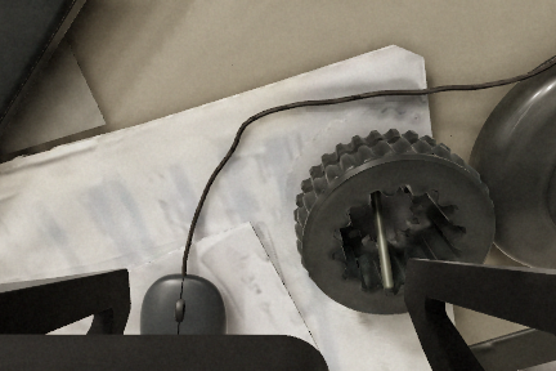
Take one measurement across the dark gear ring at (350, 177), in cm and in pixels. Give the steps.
True span: about 9.1 cm
Edge pixels: (307, 270), (469, 165)
Span in pixels = sqrt((469 - 307)^2 + (270 - 165)^2) = 193 px
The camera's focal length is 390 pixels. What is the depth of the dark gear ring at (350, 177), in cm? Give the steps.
Distance from the camera = focal length * true span / span in pixels = 390 * 9.1 / 193 = 18.4 cm
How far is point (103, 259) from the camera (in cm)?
24.9
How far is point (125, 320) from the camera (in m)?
0.120
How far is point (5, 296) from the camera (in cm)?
6.6
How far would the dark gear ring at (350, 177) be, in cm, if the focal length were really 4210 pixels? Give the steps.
Distance from the camera = focal length * true span / span in pixels = 4210 * 9.1 / 193 = 198.5 cm
